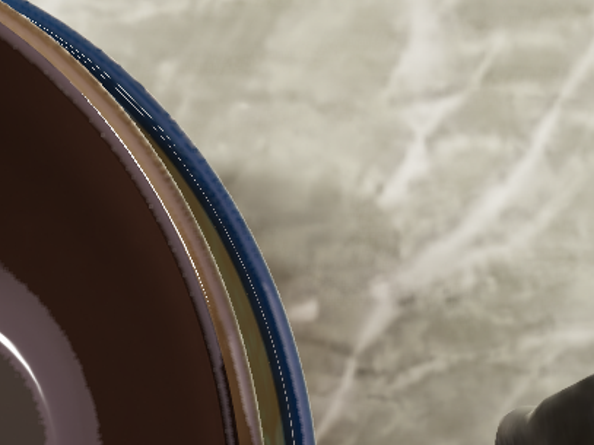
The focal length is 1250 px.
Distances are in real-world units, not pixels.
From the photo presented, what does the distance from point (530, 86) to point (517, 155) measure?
12 mm

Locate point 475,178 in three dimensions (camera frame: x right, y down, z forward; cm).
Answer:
(3.0, -0.7, 21.2)

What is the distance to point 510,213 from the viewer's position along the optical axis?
8.29 inches

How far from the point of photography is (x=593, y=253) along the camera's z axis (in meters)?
0.209

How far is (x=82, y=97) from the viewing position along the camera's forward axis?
11.3 cm

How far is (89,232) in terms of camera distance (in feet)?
0.496

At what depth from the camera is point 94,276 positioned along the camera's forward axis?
15.5 cm

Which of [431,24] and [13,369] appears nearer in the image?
[13,369]

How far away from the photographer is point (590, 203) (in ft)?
0.689

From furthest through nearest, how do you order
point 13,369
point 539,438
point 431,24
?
point 431,24, point 13,369, point 539,438

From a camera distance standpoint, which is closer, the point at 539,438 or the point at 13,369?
the point at 539,438

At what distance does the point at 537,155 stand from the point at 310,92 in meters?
0.039

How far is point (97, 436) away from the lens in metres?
0.159

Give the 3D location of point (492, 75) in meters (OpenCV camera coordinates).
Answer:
(0.033, -0.025, 0.214)

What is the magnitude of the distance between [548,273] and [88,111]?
0.115m

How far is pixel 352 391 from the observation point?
20.9 centimetres

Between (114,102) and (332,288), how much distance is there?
0.337ft

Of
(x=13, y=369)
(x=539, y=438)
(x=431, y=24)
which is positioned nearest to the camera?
(x=539, y=438)

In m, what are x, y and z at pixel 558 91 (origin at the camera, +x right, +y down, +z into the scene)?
(0.044, -0.022, 0.213)

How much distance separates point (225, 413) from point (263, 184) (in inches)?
4.27

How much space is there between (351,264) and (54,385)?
6.5cm

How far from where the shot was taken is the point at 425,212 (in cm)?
21.2
